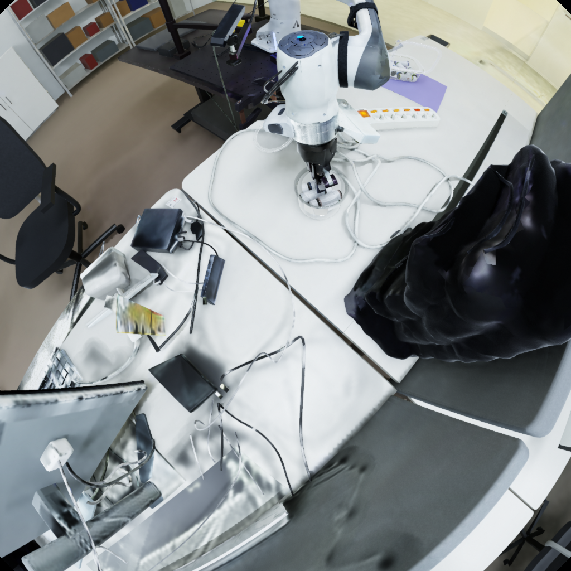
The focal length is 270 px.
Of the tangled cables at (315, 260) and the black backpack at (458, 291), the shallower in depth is the black backpack.
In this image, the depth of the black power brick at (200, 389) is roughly 536 mm.
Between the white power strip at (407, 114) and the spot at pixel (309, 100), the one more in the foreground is the spot at pixel (309, 100).
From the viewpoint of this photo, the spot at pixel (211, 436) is 534 mm away.
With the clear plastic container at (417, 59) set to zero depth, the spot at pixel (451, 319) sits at -384 mm.
